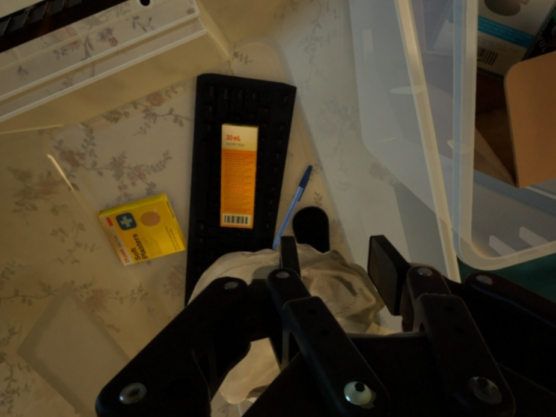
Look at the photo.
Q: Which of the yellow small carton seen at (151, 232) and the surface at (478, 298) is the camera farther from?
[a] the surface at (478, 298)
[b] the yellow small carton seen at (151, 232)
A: [b] the yellow small carton seen at (151, 232)
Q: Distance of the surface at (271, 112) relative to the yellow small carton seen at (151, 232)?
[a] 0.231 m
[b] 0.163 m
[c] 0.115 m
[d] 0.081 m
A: [a] 0.231 m
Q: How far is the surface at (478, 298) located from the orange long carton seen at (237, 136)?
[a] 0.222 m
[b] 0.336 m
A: [b] 0.336 m
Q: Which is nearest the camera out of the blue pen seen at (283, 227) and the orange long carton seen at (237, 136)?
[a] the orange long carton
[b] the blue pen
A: [a] the orange long carton
